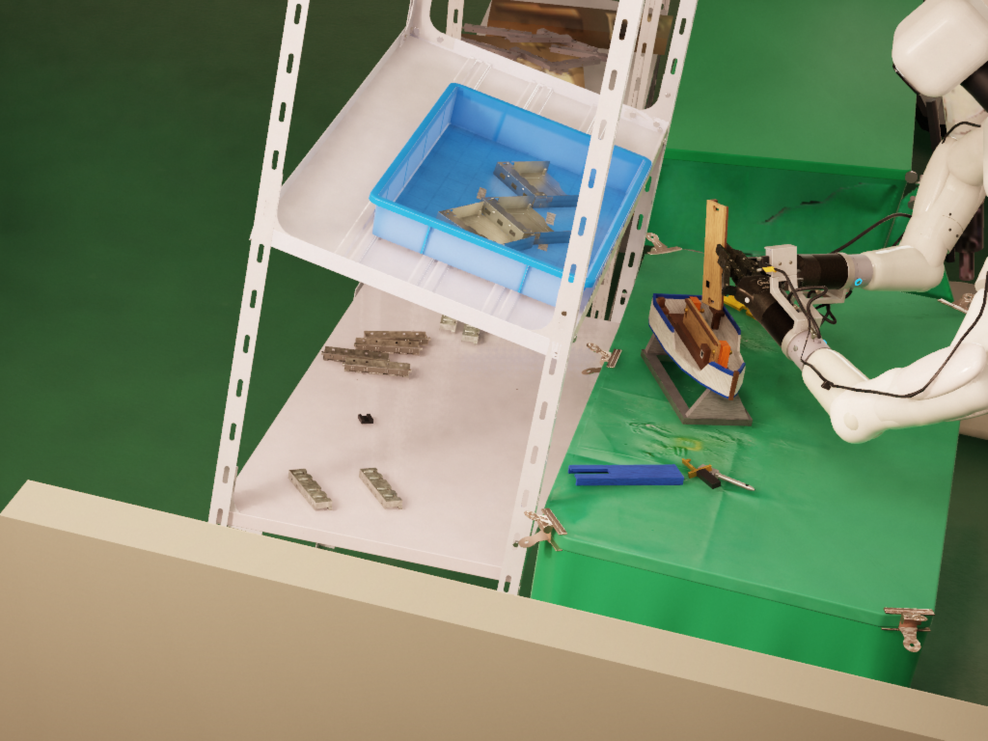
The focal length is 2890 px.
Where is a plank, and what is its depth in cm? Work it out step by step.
Pixel: (715, 271)
Edges: (712, 307), (717, 203)
Span in pixels = sqrt((717 - 712)^2 + (307 - 203)^2) = 104 px
Physical span ≈ 17.5 cm
Distance = focal length * physical span / span in pixels = 2890 * 17.5 / 104 = 486.3 cm
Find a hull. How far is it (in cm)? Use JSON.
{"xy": [661, 322], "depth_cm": 482.1}
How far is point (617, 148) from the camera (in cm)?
483.3
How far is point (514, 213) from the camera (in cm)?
462.5
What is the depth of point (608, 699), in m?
2.807
